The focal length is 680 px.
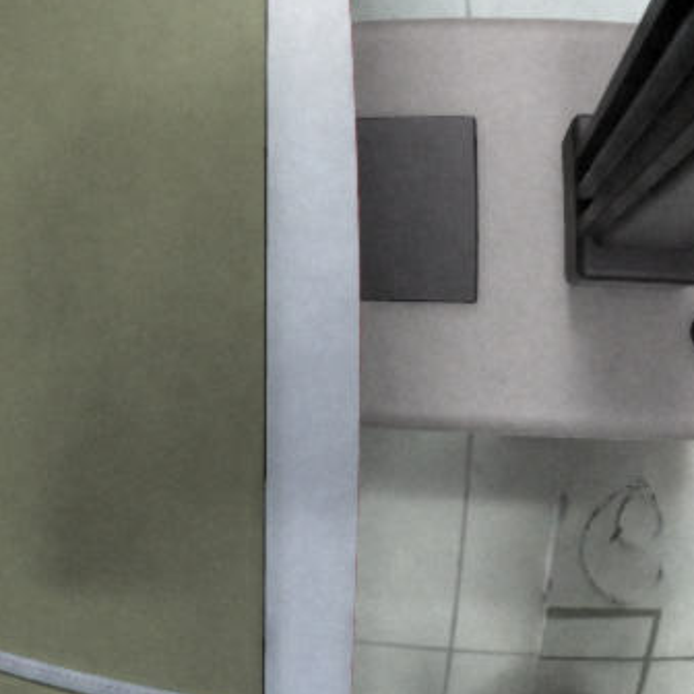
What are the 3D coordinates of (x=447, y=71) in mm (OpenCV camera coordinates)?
(115, -300, 694)

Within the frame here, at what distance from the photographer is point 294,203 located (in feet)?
0.333

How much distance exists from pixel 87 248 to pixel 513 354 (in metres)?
0.616

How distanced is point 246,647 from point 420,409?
1.992 feet

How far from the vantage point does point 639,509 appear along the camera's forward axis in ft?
2.786

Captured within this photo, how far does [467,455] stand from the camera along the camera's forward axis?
0.890 meters

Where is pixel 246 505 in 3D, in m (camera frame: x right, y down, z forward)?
(-0.015, 0.025, 0.102)

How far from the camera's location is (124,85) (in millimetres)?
106

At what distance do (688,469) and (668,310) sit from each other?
30.3cm

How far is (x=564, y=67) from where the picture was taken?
26.49 inches

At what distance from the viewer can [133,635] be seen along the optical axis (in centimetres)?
10.5

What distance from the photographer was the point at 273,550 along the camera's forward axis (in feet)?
0.337

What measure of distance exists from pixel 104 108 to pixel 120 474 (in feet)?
0.206

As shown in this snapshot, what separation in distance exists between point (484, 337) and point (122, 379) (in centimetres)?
61.0

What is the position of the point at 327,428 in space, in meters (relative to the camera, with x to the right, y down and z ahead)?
(-0.003, 0.012, 0.100)

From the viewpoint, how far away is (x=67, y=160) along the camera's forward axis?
108mm

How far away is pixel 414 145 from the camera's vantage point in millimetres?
694

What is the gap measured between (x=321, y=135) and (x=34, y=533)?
3.33 inches
